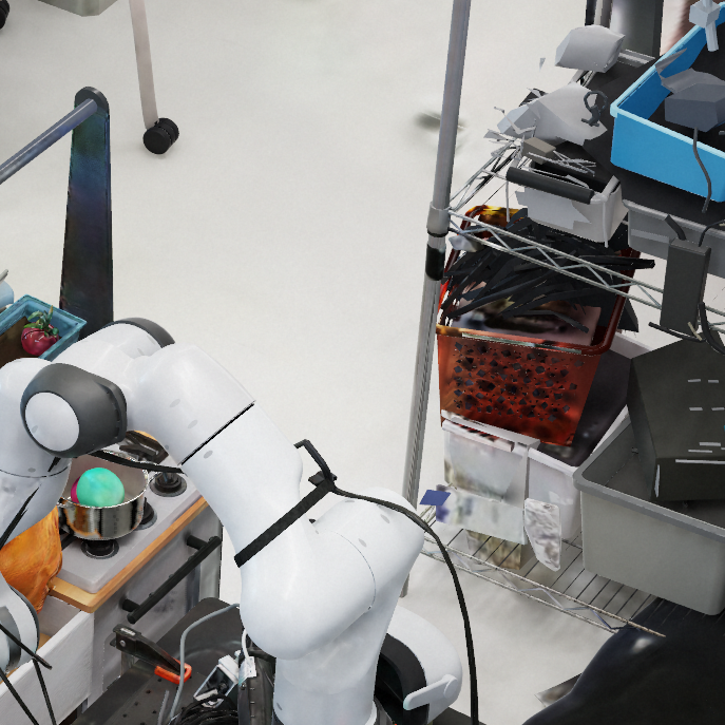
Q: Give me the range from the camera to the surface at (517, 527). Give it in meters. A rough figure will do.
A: It's 5.5 meters away.
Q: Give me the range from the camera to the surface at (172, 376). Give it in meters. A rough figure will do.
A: It's 3.8 meters away.
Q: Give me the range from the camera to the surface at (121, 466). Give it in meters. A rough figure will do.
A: It's 4.7 meters away.
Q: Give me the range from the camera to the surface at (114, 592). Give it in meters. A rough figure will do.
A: It's 4.7 meters away.
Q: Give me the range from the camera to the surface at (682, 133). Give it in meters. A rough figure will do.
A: It's 5.1 meters away.
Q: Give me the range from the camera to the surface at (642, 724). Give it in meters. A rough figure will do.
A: It's 5.2 meters away.
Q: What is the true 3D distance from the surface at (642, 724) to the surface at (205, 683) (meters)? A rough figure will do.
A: roughly 1.1 meters
